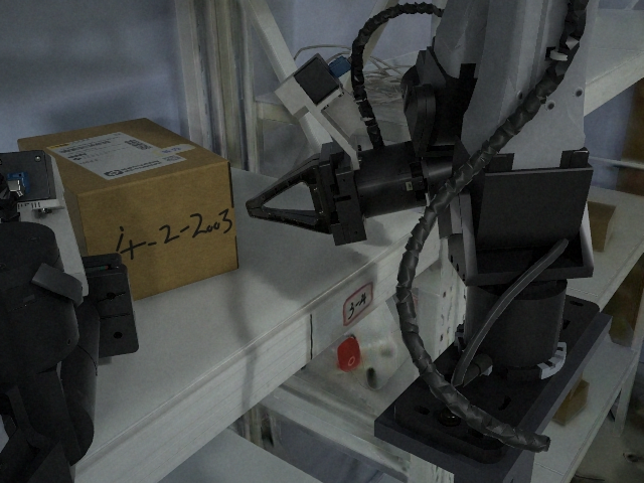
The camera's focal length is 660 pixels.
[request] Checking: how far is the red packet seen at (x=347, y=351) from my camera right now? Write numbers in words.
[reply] one thousand one hundred ninety-two millimetres
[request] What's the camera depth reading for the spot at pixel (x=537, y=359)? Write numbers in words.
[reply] four hundred twenty-seven millimetres
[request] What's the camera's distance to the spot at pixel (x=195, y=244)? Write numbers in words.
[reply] five hundred eighty-four millimetres
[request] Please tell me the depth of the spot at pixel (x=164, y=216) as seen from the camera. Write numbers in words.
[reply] five hundred fifty-seven millimetres
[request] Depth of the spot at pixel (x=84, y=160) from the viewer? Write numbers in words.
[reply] five hundred eighty-five millimetres
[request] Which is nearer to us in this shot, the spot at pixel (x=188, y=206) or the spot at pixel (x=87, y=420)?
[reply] the spot at pixel (x=87, y=420)
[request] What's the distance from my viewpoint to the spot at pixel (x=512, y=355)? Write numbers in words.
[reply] four hundred twenty-five millimetres
